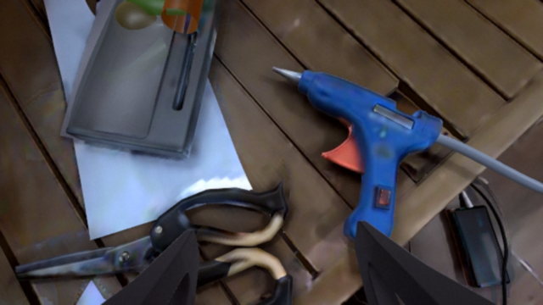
Which is nearer to the camera, would you say: the point at (218,103) or the black handled scissors at (129,252)? Tell me briefly.
Answer: the black handled scissors at (129,252)
Give me the depth of the point at (176,131). Tell me briefly.
Answer: Roughly 20.1 cm.
Say the depth of the gray rectangular container at (118,74). Answer in a sentence.
Answer: It's about 20.6 cm away.
Camera distance of the black power adapter at (480,260)? Tell me briefly.
Answer: Roughly 50.2 cm.
Pick the nearer of the orange cylinder at (193,6) and the point at (263,26). Answer in a sentence.
Answer: The orange cylinder at (193,6) sits closer.
